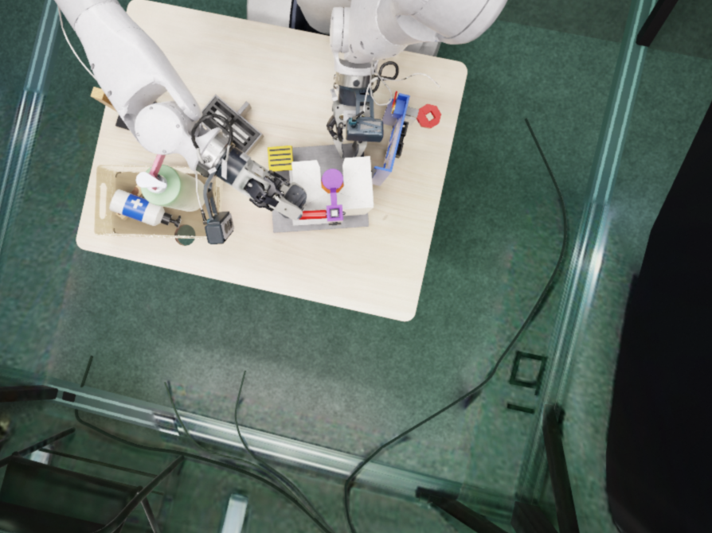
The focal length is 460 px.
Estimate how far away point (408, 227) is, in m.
1.037
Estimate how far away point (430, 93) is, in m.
1.040
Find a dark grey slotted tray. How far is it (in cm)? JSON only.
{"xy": [248, 146], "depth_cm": 103.1}
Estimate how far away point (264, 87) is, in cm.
105.7
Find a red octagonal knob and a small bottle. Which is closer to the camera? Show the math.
Red octagonal knob: at (425, 109), depth ≈ 85.2 cm
Small bottle: at (134, 204), depth ≈ 100.0 cm
Compare the depths: 85.2 < 100.0
Closer to the camera: red octagonal knob
